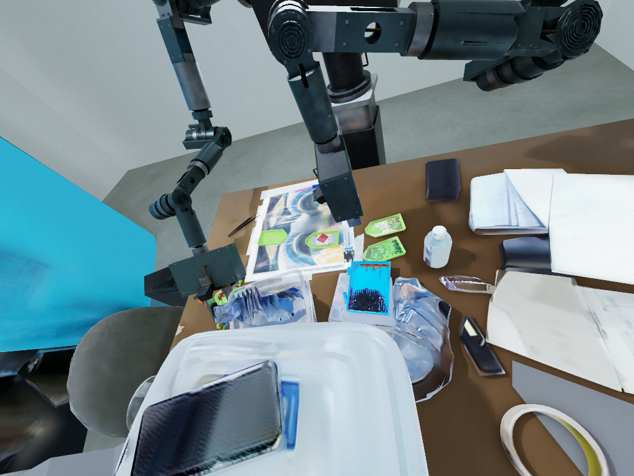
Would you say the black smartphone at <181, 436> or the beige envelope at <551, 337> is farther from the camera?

The beige envelope

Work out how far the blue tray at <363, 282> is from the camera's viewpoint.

480 millimetres

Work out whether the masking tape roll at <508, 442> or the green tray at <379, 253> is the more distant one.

The green tray

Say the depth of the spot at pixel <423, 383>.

337 millimetres

